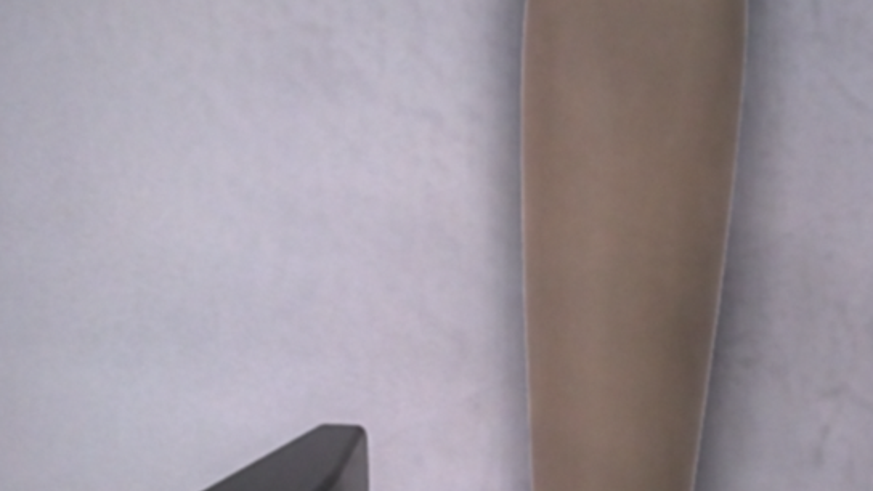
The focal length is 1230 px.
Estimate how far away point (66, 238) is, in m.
0.152
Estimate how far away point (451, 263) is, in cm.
15.1
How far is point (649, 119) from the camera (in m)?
0.127
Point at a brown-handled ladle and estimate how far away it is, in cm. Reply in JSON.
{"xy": [657, 34], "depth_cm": 12.5}
